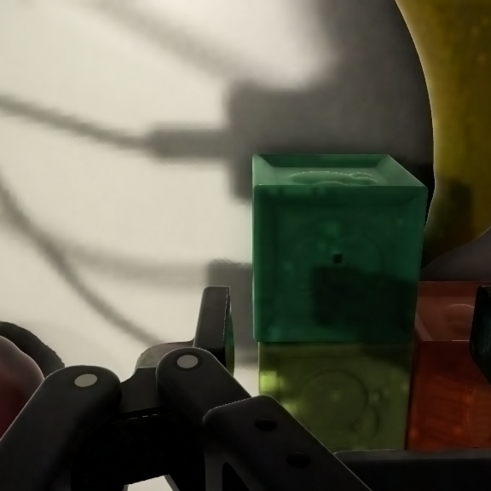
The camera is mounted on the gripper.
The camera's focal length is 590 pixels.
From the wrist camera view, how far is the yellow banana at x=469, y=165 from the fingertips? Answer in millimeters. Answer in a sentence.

From the end effector fingertips to the yellow banana at x=469, y=165 it is 73 mm.

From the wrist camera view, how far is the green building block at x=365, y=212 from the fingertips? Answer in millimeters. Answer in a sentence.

From the end effector fingertips to the green building block at x=365, y=212 it is 35 mm.

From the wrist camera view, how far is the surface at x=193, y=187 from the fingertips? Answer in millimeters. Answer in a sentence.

From the end effector fingertips to the surface at x=193, y=187 it is 94 mm.

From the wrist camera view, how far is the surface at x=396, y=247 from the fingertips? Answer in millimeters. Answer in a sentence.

From the end effector fingertips to the surface at x=396, y=247 it is 35 mm.

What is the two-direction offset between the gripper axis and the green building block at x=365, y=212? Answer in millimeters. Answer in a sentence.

To line the gripper up with the green building block at x=365, y=212 in its own frame, it should move 9 mm to the right and 20 mm up.

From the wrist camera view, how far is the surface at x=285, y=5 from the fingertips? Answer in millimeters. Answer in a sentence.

From the end effector fingertips to the surface at x=285, y=5 it is 114 mm.

